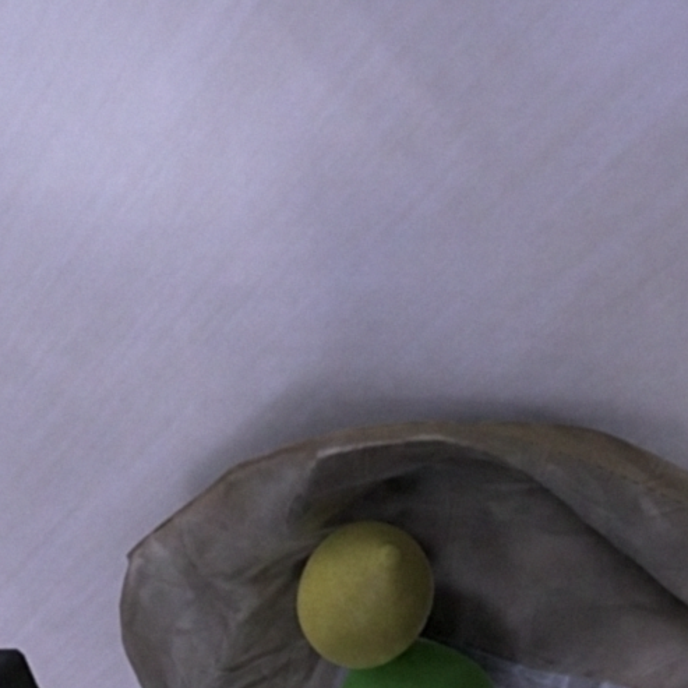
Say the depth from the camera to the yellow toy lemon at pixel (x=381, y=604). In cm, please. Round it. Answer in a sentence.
From where the picture was taken, the yellow toy lemon at pixel (x=381, y=604) is about 13 cm away.
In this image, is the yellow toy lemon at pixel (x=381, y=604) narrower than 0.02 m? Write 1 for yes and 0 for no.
0
